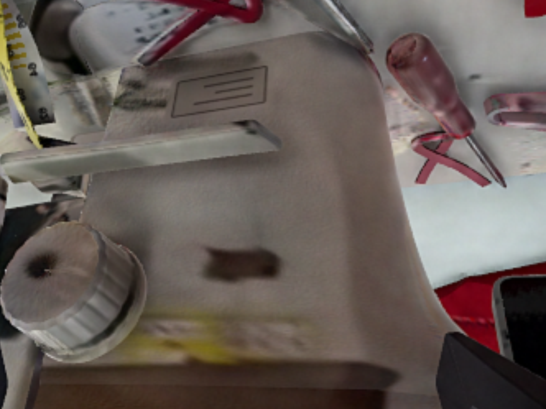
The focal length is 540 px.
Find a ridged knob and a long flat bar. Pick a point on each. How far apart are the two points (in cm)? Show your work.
Ridged knob: at (87, 288), depth ≈ 17.5 cm
Long flat bar: at (71, 163), depth ≈ 21.6 cm
Difference in the image plane ≈ 4.5 cm
Depth difference = 21.6 - 17.5 = 4.1 cm
Distance = √(difference in the image plane² + depth difference²) = √(4.5² + 4.1²) = 6.1 cm
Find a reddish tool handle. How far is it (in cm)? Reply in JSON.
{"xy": [426, 66], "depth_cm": 23.6}
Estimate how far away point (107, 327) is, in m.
0.185
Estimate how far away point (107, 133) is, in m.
0.255
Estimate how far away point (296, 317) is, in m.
0.176
